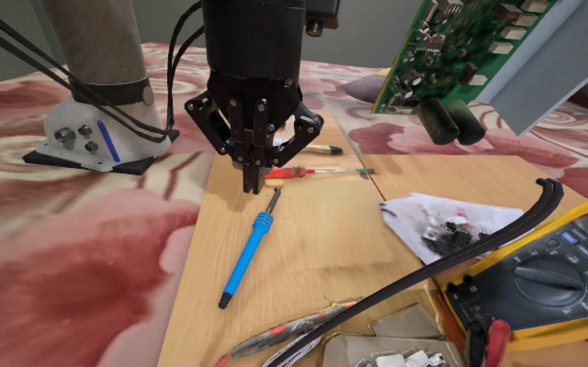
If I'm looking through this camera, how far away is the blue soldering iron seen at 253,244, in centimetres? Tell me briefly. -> Around 32.6 cm.
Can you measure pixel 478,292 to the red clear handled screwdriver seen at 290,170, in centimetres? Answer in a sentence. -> It comes to 31.7 cm.
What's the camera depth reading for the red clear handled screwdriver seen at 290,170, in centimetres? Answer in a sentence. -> It's 47.2 cm away.
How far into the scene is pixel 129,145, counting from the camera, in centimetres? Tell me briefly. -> Approximately 45.6 cm.
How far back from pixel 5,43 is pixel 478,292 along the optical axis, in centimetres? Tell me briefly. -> Roughly 14.8 cm.
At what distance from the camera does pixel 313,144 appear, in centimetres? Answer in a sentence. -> It's 60.7 cm away.
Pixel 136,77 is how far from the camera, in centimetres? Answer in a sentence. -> Pixel 136,77 sits about 42.6 cm away.
